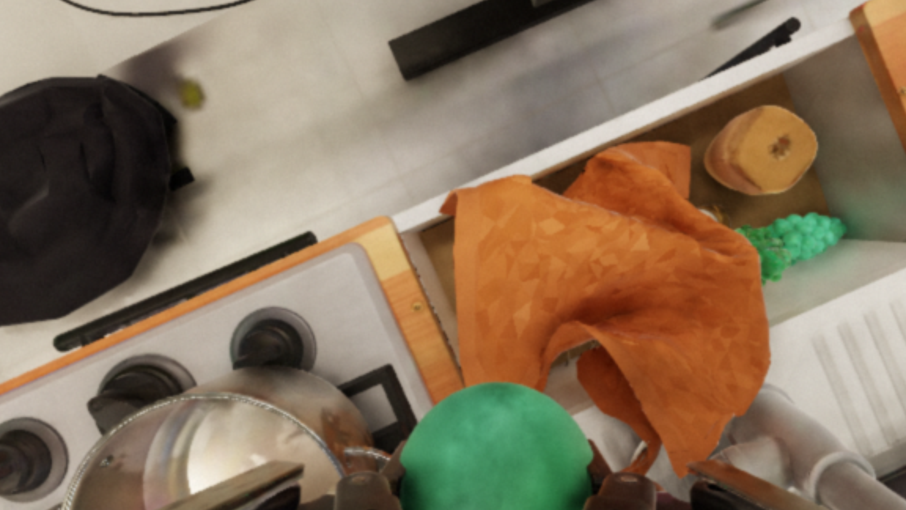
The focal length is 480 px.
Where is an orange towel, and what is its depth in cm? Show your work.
Position in the image: (666, 376)
Edge pixels: (457, 337), (762, 295)
Size in the image = √((762 - 457)² + (337 - 295)²) = 308 px
Physical size ≈ 17.0 cm
Distance from the camera = focal length × physical size / size in the image = 480 × 17.0 / 308 = 26.5 cm
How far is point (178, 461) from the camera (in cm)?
26.1
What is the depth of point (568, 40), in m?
0.87
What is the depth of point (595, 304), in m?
0.29
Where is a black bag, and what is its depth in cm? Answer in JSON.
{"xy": [36, 240], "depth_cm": 74.0}
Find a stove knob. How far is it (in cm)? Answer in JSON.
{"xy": [7, 457], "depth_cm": 26.5}
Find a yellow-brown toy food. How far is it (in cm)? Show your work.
Position in the image: (754, 156)
Edge pixels: (727, 124), (797, 180)
Size in the image = √((797 - 727)² + (180 - 124)²) = 90 px
Physical size ≈ 6.2 cm
Distance from the camera = focal length × physical size / size in the image = 480 × 6.2 / 90 = 33.1 cm
